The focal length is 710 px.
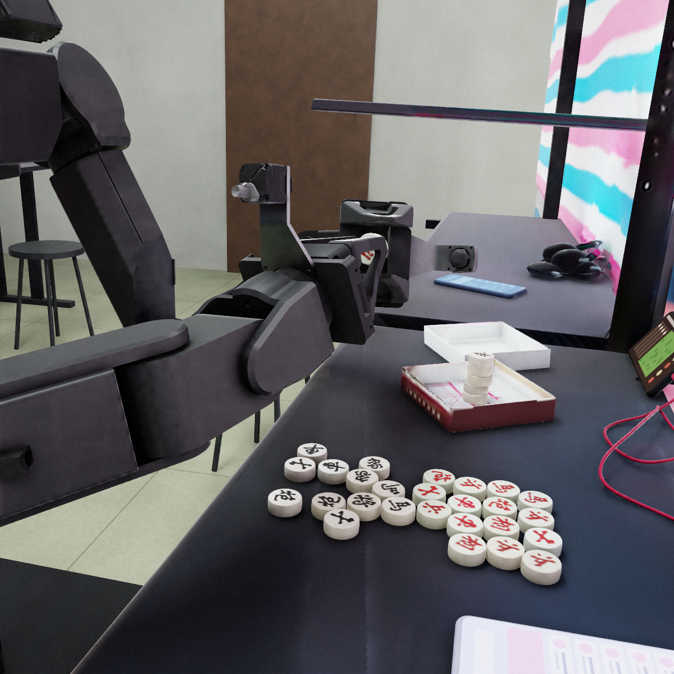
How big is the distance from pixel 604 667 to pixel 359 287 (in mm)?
285

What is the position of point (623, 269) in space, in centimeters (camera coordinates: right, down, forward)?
(37.6, -8.8, 93.3)

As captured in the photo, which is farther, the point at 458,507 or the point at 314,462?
the point at 314,462

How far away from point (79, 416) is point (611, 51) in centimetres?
151.1

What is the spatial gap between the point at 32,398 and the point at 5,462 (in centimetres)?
3.4

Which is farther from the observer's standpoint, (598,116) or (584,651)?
(598,116)

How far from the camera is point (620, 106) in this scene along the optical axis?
140.4 cm

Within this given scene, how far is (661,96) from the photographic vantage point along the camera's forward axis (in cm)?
86.6

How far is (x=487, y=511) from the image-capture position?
1.794ft

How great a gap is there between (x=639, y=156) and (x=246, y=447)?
1.478m

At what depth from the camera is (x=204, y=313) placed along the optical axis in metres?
0.491

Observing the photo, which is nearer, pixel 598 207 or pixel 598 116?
pixel 598 116

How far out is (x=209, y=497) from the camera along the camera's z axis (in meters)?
1.976

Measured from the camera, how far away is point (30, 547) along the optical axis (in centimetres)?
172.6

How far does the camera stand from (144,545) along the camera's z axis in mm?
1754

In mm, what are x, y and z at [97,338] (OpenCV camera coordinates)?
(-138, 1, 410)

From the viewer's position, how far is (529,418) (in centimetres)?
72.5
